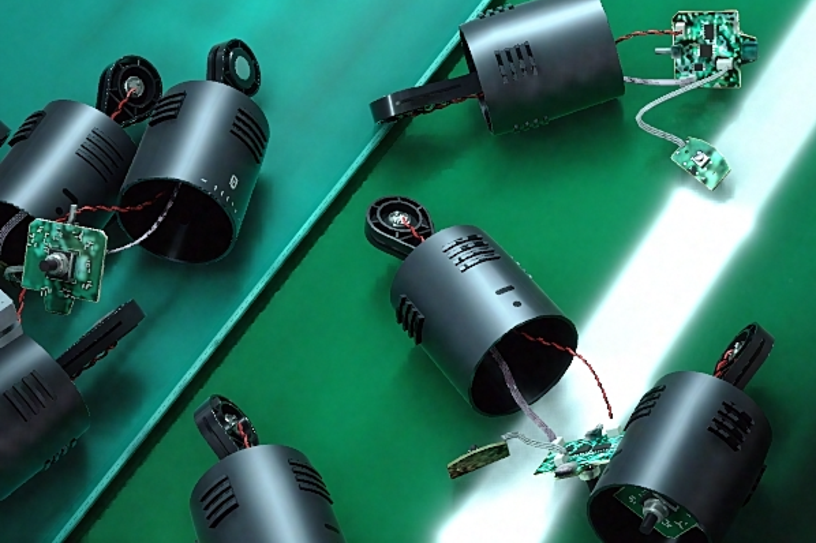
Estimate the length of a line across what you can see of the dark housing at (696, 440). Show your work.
Physical span ~ 5.8 cm
Edges: (634, 409), (762, 474)
Apparent span = sqrt((762 - 634)**2 + (474 - 409)**2) = 144 px
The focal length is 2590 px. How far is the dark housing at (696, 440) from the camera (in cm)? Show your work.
Distance from the camera = focal length * physical span / apparent span = 2590 * 5.8 / 144 = 104.3 cm
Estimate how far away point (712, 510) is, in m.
1.02
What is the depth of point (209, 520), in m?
1.04
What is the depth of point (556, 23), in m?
1.19
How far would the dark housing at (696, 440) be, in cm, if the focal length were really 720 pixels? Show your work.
Distance from the camera = focal length * physical span / apparent span = 720 * 5.8 / 144 = 29.0 cm
